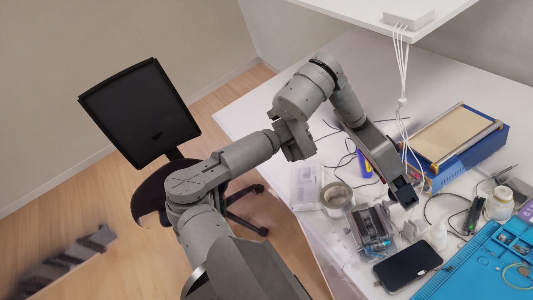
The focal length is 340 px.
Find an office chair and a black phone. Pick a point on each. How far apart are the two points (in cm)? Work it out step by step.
Office chair: at (124, 102), depth ≈ 190.2 cm
Black phone: at (412, 262), depth ≈ 88.1 cm
Difference across the image ≈ 130.1 cm
Depth difference = 190.2 - 88.1 = 102.1 cm
Total distance = √(difference across the image² + depth difference²) = √(130.1² + 102.1²) = 165.4 cm
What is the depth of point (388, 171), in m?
0.676
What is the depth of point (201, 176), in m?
0.686
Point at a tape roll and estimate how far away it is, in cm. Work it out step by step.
Pixel: (328, 191)
Edges: (333, 182), (341, 217)
Size in the image = √((341 - 333)² + (217 - 182)²) = 36 px
Physical size ≈ 11.5 cm
Depth = focal length · physical size / size in the image = 340 · 11.5 / 36 = 108.6 cm
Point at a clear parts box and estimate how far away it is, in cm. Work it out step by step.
Pixel: (312, 175)
Edges: (291, 184), (324, 184)
Size in the image = 324 - 291 = 33 px
Physical size ≈ 11.1 cm
Depth = focal length · physical size / size in the image = 340 · 11.1 / 33 = 114.4 cm
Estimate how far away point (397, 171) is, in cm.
68.6
